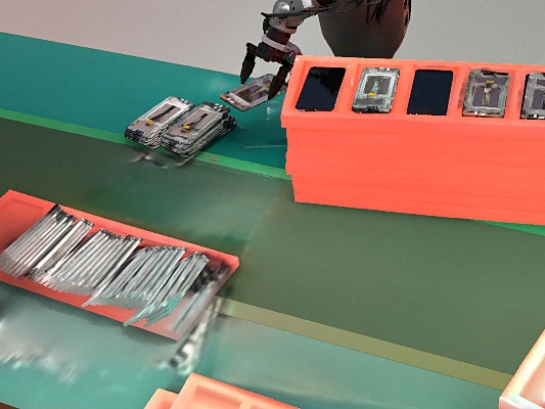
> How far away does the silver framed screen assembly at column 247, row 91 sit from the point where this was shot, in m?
~2.25 metres
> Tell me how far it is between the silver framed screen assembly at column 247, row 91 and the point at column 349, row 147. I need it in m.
~0.34 metres
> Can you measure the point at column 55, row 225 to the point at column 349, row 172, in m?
~0.57 metres
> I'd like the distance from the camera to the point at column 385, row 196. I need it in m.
~2.05 metres
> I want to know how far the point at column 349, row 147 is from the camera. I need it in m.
~2.01 metres
